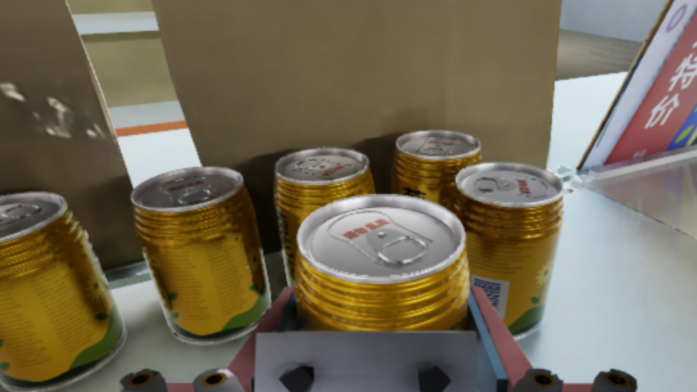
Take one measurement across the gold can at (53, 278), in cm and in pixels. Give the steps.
Physical span ≈ 10.5 cm
Endpoints: (53, 193), (53, 390)
Span in the image = 390 - 193 = 197 px
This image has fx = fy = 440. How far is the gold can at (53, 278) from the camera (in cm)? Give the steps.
Depth = focal length · physical span / span in the image = 440 · 10.5 / 197 = 23.5 cm
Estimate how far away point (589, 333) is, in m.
0.27
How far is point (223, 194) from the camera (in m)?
0.24
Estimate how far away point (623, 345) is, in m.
0.26
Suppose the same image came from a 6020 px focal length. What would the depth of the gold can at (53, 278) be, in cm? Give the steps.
Depth = focal length · physical span / span in the image = 6020 · 10.5 / 197 = 320.9 cm
